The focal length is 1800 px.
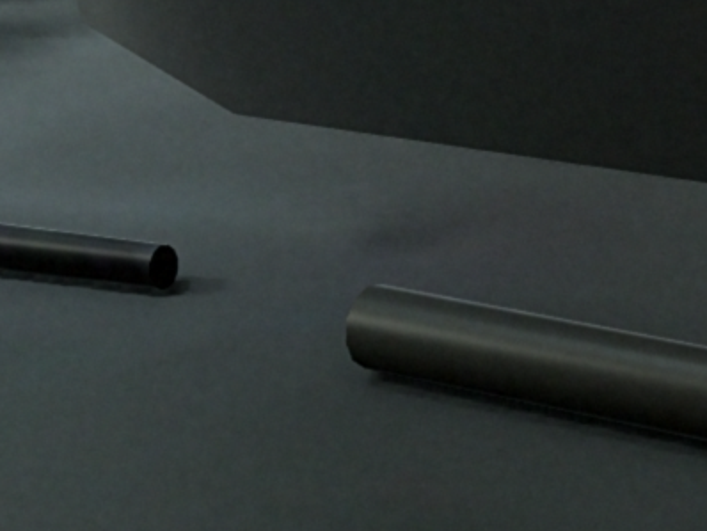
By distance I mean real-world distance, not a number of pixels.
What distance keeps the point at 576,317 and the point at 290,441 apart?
6.8 centimetres

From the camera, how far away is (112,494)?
305mm

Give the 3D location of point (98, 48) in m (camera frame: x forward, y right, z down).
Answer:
(0.640, -0.090, -0.077)

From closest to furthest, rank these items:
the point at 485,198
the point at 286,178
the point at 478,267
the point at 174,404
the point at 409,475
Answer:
the point at 409,475
the point at 174,404
the point at 478,267
the point at 485,198
the point at 286,178

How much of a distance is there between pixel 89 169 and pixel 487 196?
12.4 cm

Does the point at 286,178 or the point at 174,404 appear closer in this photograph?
the point at 174,404

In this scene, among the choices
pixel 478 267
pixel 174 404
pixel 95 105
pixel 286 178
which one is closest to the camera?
pixel 174 404

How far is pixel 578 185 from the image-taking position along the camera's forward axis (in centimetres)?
42.6

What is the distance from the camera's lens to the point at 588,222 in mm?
400

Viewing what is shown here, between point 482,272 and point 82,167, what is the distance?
0.16m

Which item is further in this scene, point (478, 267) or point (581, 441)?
point (478, 267)

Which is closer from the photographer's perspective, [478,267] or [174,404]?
[174,404]

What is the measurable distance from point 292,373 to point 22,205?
15.3 cm

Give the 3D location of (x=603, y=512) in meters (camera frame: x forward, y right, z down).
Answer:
(0.275, 0.038, 0.038)

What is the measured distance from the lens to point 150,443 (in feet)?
1.06

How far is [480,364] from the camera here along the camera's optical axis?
1.022 feet

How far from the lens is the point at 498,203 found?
1.382ft

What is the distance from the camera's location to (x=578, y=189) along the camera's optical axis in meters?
0.42

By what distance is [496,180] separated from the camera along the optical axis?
1.436 feet

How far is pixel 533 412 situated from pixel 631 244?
0.271 feet

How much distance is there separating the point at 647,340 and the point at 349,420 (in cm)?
5.7

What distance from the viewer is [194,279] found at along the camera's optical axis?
1.313ft

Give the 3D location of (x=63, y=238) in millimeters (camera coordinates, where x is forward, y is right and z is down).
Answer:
(406, -65, -6)
